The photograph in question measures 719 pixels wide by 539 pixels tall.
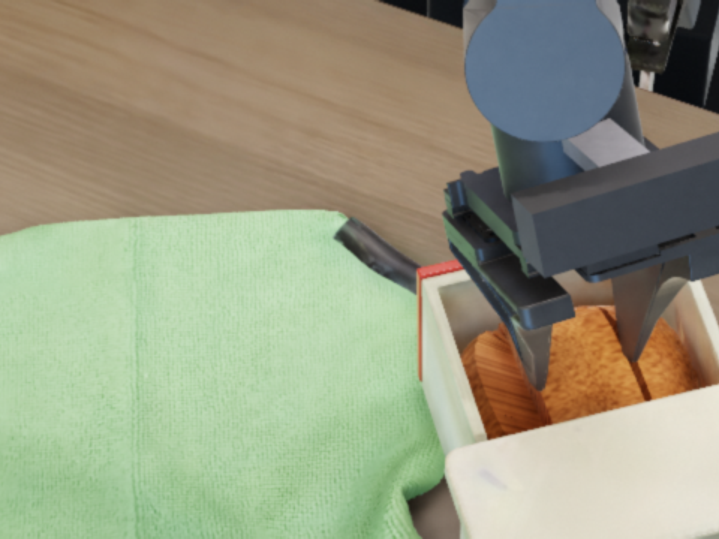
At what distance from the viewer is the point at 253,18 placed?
1.56 m

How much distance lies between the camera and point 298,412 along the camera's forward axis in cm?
143.6

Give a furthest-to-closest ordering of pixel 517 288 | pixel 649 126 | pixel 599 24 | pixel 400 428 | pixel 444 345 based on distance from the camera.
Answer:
pixel 649 126, pixel 400 428, pixel 444 345, pixel 517 288, pixel 599 24

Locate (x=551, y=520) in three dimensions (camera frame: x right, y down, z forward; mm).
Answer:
(76, 99, 1281)

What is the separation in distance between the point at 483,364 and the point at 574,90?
253mm

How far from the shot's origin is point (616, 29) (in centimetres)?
113.6

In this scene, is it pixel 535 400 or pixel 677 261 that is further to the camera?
pixel 535 400

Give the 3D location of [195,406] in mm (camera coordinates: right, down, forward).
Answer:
(-73, 61, 1438)

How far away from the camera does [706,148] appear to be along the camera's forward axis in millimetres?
1173

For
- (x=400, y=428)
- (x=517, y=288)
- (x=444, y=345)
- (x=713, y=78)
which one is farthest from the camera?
(x=713, y=78)

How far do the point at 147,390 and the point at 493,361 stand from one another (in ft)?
0.53

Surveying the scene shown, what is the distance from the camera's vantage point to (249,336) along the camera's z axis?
145.8 cm

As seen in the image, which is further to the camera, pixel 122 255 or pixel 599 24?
pixel 122 255

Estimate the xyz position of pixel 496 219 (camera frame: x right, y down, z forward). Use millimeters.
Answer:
(53, -19, 1242)

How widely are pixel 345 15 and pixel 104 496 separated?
288 mm

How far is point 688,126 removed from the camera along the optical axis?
4.998 ft

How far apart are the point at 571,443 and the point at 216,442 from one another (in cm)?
19.5

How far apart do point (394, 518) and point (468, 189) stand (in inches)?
7.04

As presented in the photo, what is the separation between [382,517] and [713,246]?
237 mm

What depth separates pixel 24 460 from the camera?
55.99 inches

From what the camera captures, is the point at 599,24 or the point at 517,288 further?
the point at 517,288

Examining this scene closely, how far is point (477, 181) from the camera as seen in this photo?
127.6cm

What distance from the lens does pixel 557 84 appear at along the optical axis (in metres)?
1.14
